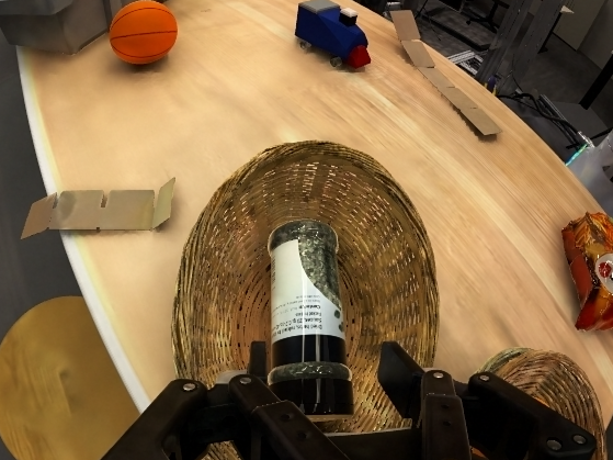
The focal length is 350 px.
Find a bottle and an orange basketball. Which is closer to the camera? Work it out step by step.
Bottle: pixel (303, 258), depth ≈ 21.4 cm
Orange basketball: pixel (155, 25), depth ≈ 33.0 cm
Compare the depths: 21.4 < 33.0
Closer to the camera: bottle
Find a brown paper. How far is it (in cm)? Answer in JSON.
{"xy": [489, 127], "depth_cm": 35.8}
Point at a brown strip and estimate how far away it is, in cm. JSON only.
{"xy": [133, 215], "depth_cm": 28.2}
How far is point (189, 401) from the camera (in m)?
0.099
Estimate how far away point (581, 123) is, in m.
0.614
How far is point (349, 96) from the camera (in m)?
0.372
